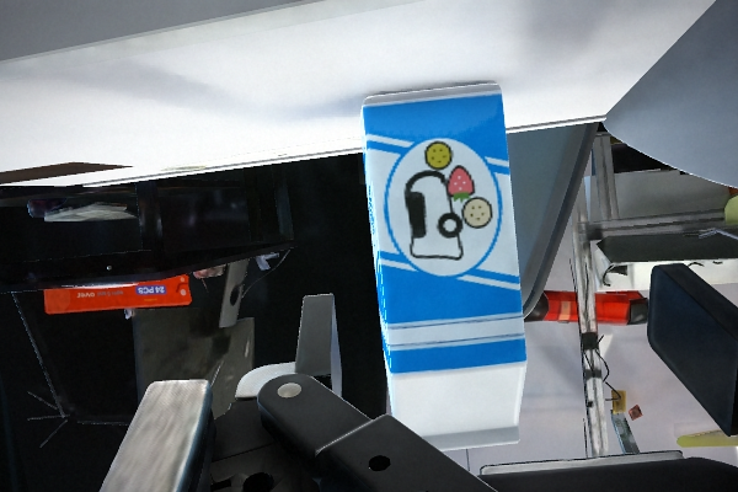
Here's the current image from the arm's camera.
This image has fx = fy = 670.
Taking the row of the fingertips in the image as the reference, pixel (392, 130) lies above it.
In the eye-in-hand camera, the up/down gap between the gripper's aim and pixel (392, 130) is 4 cm up.
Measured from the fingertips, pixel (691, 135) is 19 cm away.
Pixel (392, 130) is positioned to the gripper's left.
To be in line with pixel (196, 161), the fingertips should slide 11 cm left.
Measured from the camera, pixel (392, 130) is 18 cm away.
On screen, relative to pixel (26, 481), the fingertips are higher.
